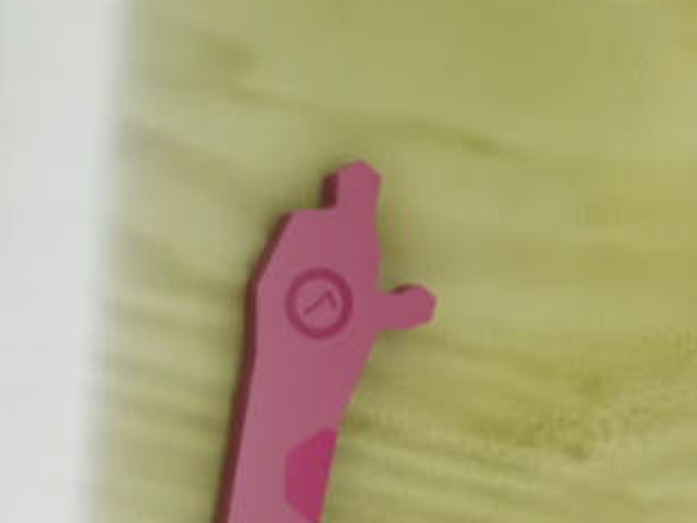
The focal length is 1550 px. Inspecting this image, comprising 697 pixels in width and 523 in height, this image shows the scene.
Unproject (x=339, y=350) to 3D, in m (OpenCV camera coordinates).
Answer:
(-0.001, 0.014, 0.244)

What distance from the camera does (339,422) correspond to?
0.801ft

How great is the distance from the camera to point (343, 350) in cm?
24.5

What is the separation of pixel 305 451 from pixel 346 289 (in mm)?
26

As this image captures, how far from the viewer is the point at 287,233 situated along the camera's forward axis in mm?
242

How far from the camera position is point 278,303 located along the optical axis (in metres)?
0.241

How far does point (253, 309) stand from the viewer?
0.242m

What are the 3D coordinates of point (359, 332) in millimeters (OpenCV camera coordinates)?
(2, 11, 246)

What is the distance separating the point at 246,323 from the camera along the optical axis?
0.804 feet

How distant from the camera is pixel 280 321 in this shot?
0.241 meters

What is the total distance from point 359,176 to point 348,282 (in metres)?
0.017

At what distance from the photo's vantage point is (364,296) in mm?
246

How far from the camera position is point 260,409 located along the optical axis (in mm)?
240

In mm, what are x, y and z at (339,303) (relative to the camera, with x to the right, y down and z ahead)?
(-1, 7, 245)
